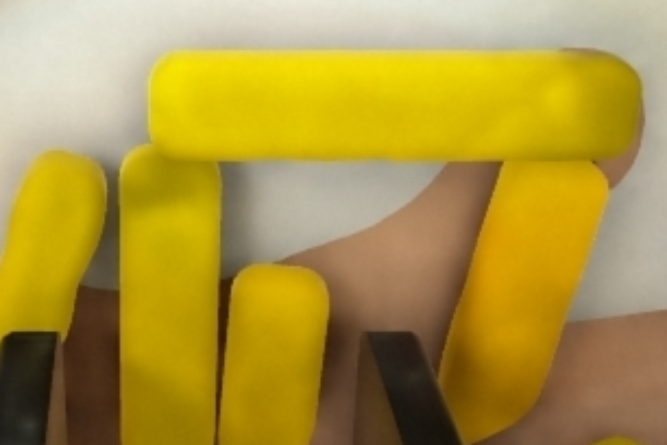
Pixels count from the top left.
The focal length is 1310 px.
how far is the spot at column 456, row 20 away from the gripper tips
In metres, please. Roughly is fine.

0.05 meters.

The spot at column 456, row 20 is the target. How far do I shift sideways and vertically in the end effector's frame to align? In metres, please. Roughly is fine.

Right 0.03 meters, up 0.04 meters.

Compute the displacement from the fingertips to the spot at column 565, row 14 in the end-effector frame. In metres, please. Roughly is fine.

Right 0.04 meters, up 0.04 meters, forward 0.01 meters.

